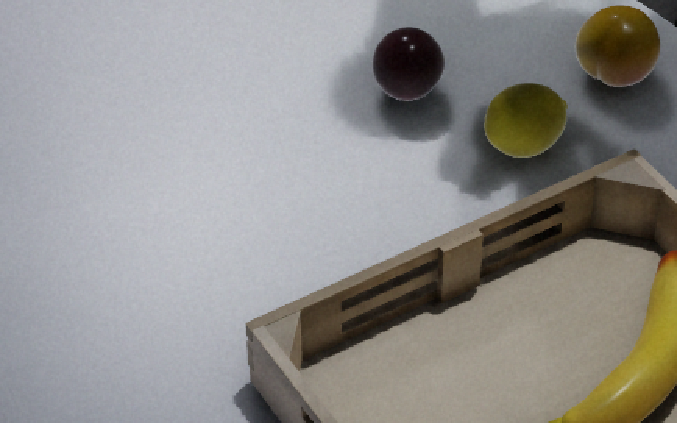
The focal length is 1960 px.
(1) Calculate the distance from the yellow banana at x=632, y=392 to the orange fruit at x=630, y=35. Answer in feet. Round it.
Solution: Approximately 1 ft.
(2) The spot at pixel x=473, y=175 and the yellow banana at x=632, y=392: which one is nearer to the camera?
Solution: The yellow banana at x=632, y=392 sits closer.
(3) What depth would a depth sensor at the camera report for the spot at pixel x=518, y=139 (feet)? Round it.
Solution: The depth is 4 ft.
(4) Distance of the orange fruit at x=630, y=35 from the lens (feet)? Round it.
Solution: About 5 ft from the camera.
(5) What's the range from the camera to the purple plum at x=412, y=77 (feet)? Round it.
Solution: Roughly 5 ft.
